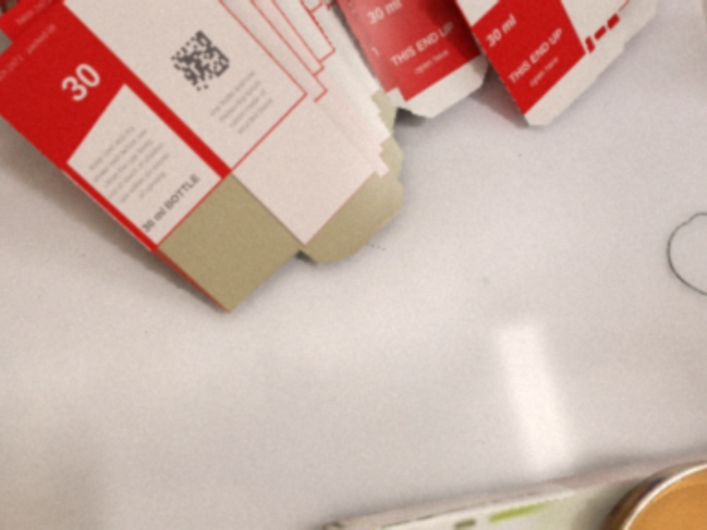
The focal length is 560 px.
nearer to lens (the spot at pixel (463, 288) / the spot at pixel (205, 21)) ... spot at pixel (205, 21)
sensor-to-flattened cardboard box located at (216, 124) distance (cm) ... 27.0
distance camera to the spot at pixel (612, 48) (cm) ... 35.0
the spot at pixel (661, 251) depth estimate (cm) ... 33.3
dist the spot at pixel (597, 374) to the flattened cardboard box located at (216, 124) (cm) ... 23.6
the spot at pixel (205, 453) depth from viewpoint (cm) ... 26.5
